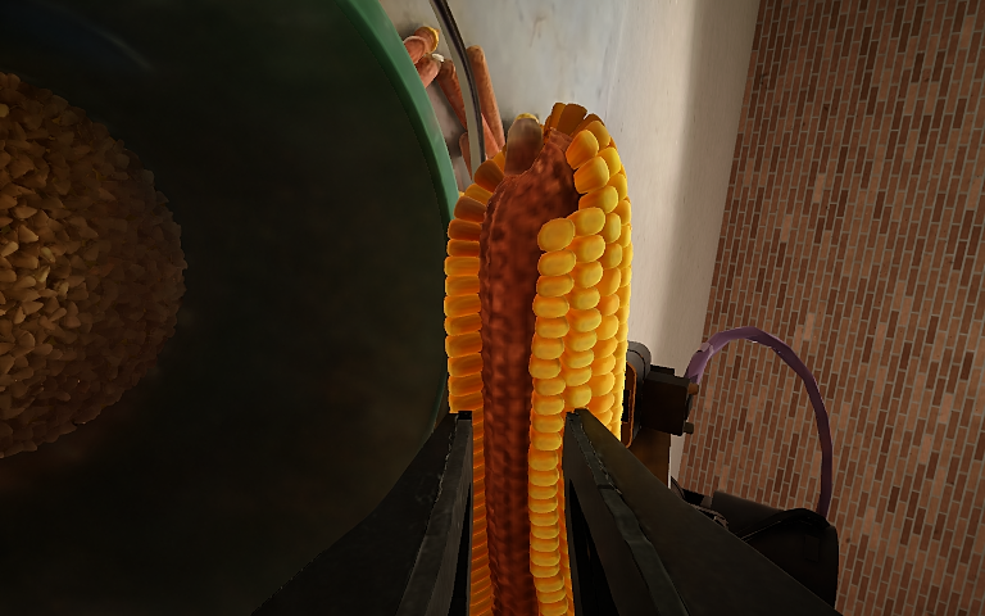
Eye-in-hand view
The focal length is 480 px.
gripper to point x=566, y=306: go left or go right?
Right, judging by the image.

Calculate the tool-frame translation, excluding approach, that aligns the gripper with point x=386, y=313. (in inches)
You'd move 2.9 in to the left and 3.1 in down.

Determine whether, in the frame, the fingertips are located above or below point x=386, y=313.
The fingertips appear below point x=386, y=313 in the frame.

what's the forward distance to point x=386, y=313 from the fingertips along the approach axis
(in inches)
That'd be 7.2 in.

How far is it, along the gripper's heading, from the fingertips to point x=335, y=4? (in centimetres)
14.4 cm along the approach axis.

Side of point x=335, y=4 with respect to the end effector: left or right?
Should be left.

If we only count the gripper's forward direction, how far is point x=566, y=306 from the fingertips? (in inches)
Something like 0.7 in.

